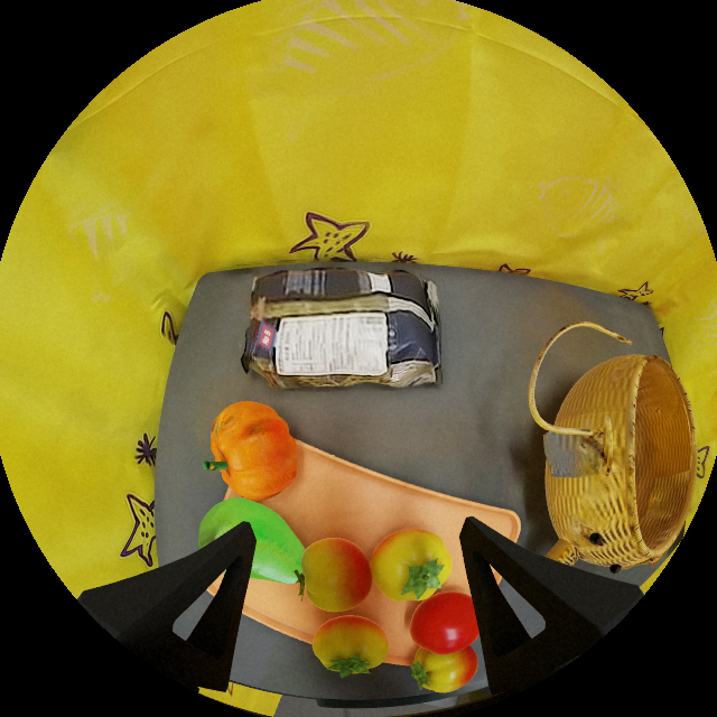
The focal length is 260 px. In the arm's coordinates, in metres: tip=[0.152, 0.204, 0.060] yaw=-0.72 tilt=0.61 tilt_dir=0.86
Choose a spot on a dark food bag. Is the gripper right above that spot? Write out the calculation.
Dark food bag: pixel (287, 328)
Spot straight below the gripper: (358, 492)
Offset right in the image ≈ -0.065 m
Offset up in the image ≈ 0.147 m
Image right, in the arm's axes = (cos(yaw), sin(yaw)) = (cos(-0.72), sin(-0.72)) = (0.752, -0.659)
Image up, in the arm's axes = (-sin(yaw), cos(yaw)) = (0.659, 0.752)
Move = offset right · image right + offset up · image up = -0.065 · (0.752, -0.659) + 0.147 · (0.659, 0.752) = (0.048, 0.153) m
Target = tip + move = (0.152, 0.204) + (0.048, 0.153) = (0.200, 0.357) m
Distance to move = √(0.048² + 0.153²) = 0.160 m
Lined up (within 0.02 m)? 0.160 ≥ 0.02, so no
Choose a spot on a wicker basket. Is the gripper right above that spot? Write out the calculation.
Wicker basket: pixel (620, 457)
Spot straight below the gripper: (358, 492)
Offset right in the image ≈ 0.200 m
Offset up in the image ≈ 0.006 m
Image right, in the arm's axes = (cos(yaw), sin(yaw)) = (cos(-0.72), sin(-0.72)) = (0.752, -0.659)
Image up, in the arm's axes = (-sin(yaw), cos(yaw)) = (0.659, 0.752)
Move = offset right · image right + offset up · image up = 0.200 · (0.752, -0.659) + 0.006 · (0.659, 0.752) = (0.154, -0.127) m
Target = tip + move = (0.152, 0.204) + (0.154, -0.127) = (0.306, 0.077) m
Distance to move = √(0.154² + (-0.127)²) = 0.200 m
Lined up (within 0.02 m)? 0.200 ≥ 0.02, so no
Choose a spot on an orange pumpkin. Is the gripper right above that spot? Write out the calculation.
Orange pumpkin: pixel (260, 449)
Spot straight below the gripper: (358, 492)
Offset right in the image ≈ -0.068 m
Offset up in the image ≈ 0.038 m
Image right, in the arm's axes = (cos(yaw), sin(yaw)) = (cos(-0.72), sin(-0.72)) = (0.752, -0.659)
Image up, in the arm's axes = (-sin(yaw), cos(yaw)) = (0.659, 0.752)
Move = offset right · image right + offset up · image up = -0.068 · (0.752, -0.659) + 0.038 · (0.659, 0.752) = (-0.026, 0.073) m
Target = tip + move = (0.152, 0.204) + (-0.026, 0.073) = (0.126, 0.277) m
Distance to move = √((-0.026)² + 0.073²) = 0.077 m
Lined up (within 0.02 m)? 0.077 ≥ 0.02, so no
